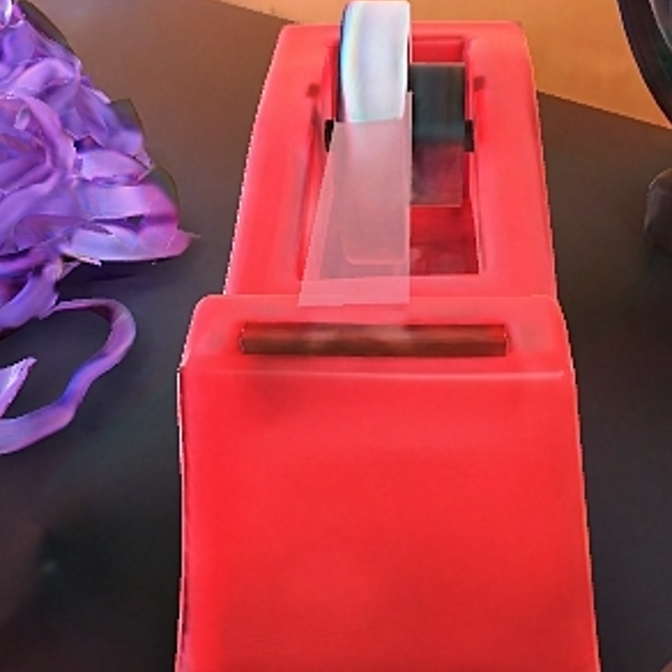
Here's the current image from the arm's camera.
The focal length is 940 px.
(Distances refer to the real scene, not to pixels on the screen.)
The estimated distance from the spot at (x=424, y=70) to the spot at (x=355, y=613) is 10.2 cm.
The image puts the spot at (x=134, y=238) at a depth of 26.3 cm.
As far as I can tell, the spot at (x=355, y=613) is 12.2 cm from the camera.
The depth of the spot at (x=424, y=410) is 10.5 cm.
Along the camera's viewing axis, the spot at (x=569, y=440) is 10.6 cm out.
